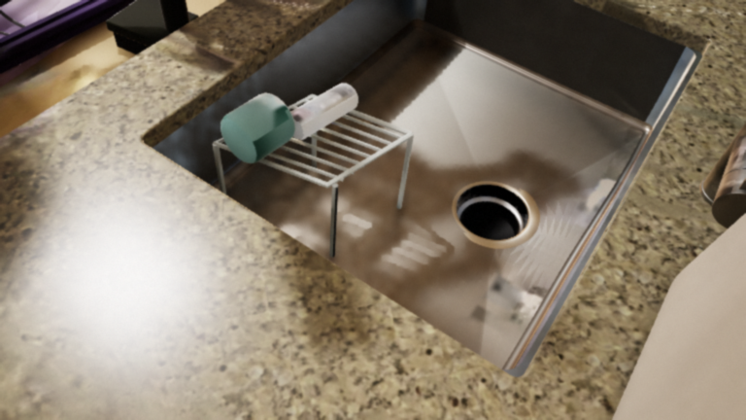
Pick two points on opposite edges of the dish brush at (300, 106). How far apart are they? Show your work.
Real span ≈ 14.0 cm
Edges: (226, 144), (347, 83)
Apparent span = √((347 − 226)² + (144 − 83)²) = 136 px
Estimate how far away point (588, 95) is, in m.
0.883
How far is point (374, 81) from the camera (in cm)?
88.1
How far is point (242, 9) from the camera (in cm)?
71.2
